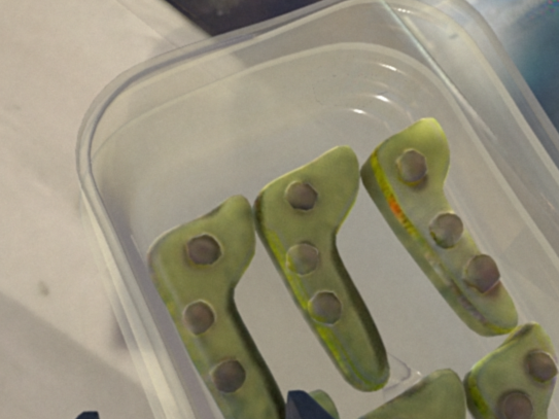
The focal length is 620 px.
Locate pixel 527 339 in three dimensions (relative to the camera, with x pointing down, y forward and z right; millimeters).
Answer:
(38, 186, 70)

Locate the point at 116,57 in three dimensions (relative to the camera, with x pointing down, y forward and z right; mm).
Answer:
(-63, 251, -68)

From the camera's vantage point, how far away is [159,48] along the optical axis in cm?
25.5

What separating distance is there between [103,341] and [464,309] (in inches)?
4.59

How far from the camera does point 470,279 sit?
0.183 metres

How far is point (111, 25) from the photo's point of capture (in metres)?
0.257

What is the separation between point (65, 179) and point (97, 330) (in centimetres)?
6.0

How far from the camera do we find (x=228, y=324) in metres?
0.172

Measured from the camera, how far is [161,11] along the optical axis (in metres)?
0.266

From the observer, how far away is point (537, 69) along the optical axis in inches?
11.58

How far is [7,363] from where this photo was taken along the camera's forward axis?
0.646ft

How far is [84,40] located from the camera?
0.252m
